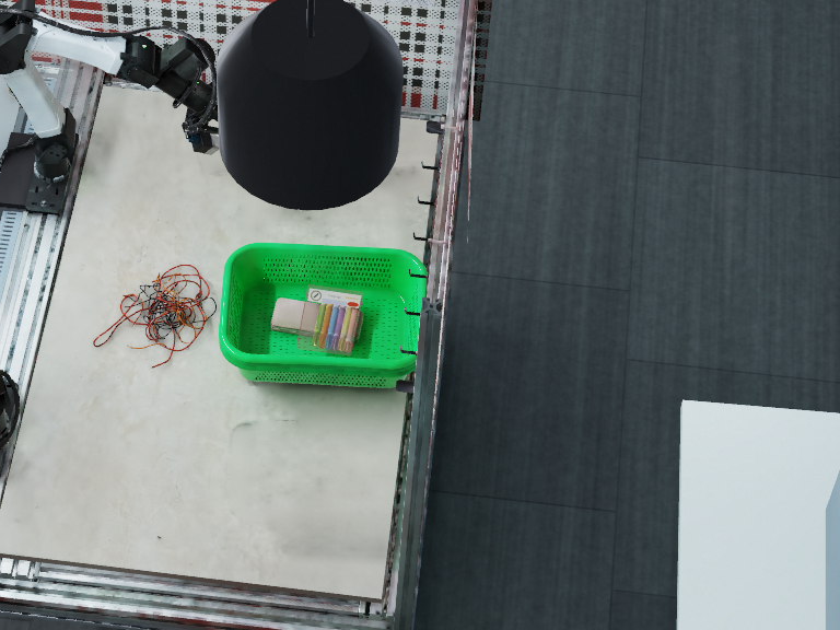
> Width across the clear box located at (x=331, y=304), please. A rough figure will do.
About 0.1m.
